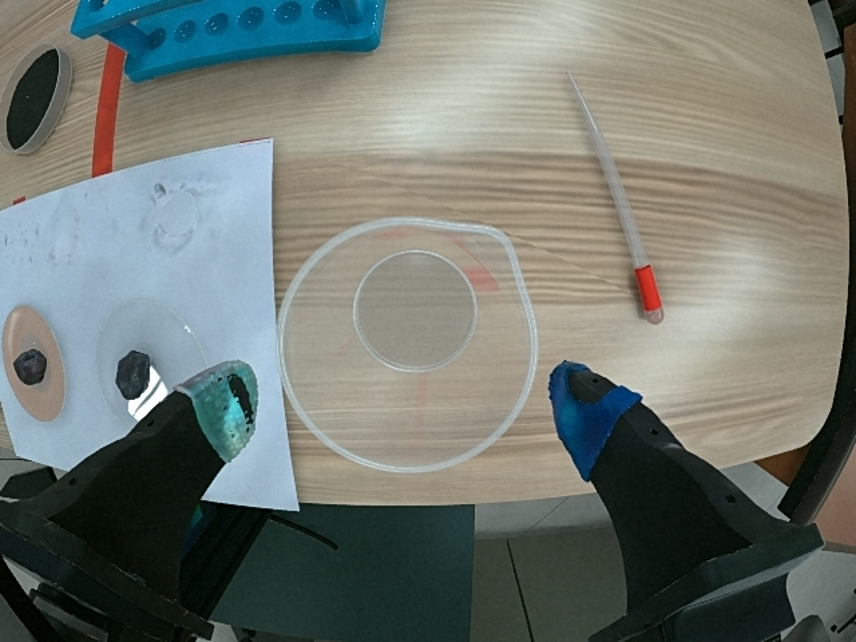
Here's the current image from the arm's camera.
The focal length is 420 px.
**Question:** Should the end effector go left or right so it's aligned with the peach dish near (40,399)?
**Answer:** Left.

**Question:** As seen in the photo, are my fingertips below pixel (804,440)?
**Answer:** No.

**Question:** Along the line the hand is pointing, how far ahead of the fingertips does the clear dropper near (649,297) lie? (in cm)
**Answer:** 7 centimeters.

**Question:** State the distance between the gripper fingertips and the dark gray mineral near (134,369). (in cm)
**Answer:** 17 centimeters.

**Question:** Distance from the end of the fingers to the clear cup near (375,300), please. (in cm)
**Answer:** 8 centimeters.

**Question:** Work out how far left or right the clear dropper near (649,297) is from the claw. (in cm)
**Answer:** Right 13 centimeters.

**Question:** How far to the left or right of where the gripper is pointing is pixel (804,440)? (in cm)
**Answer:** Right 31 centimeters.

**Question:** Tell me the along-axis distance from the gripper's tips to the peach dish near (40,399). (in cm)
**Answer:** 4 centimeters.

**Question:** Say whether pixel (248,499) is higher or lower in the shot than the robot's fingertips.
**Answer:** Lower.

